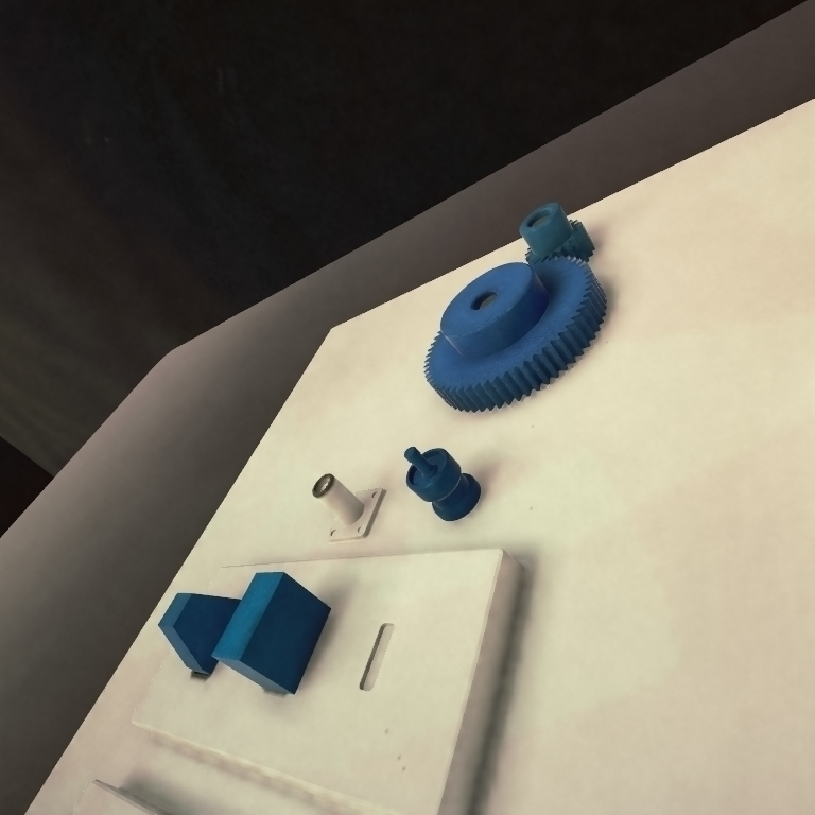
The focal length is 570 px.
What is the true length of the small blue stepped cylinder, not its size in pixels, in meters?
0.023
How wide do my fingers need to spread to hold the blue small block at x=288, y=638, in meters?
0.021
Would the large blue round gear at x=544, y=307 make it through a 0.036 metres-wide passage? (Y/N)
N
